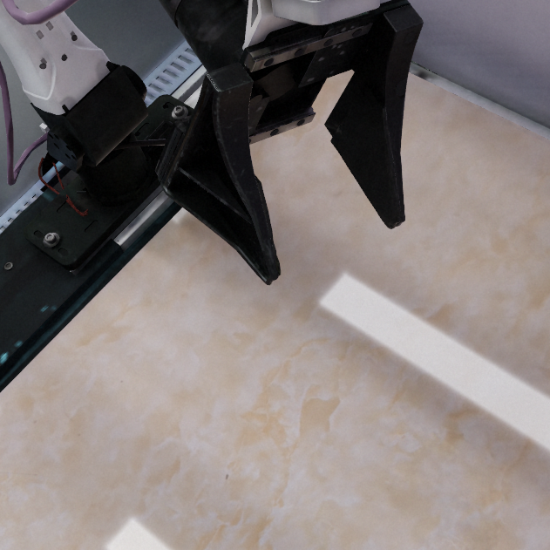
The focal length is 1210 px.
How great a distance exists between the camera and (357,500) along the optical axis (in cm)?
92.7

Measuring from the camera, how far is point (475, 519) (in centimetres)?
89.8

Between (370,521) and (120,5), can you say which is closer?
(370,521)

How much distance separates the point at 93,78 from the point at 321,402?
12.82 inches

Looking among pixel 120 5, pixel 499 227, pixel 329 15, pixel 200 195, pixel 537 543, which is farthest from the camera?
pixel 120 5

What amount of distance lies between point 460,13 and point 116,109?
346mm

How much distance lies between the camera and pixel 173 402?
39.83 inches

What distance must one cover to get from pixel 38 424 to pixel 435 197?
39.6 centimetres

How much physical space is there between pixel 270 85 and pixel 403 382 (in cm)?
37.7

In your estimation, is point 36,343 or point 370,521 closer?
point 370,521

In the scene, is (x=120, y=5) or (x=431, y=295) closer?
(x=431, y=295)

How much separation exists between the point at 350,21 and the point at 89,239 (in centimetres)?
52.2

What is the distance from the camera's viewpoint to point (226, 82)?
23.35 inches

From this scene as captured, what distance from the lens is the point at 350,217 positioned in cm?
107.4

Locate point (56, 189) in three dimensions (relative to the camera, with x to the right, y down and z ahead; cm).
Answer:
(-21.2, -8.3, 117.3)

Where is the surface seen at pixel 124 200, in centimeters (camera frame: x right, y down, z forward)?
(-13.9, -6.9, 111.3)

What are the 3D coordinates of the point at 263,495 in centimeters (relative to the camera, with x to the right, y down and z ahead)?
(-0.9, 17.3, 94.7)

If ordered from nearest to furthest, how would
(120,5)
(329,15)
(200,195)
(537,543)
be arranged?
1. (329,15)
2. (200,195)
3. (537,543)
4. (120,5)

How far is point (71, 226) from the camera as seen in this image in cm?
111.6

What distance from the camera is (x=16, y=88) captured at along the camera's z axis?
126.1 centimetres

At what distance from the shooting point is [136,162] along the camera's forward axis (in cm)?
110.0

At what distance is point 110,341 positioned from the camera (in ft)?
3.477

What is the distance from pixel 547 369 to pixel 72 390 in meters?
0.400
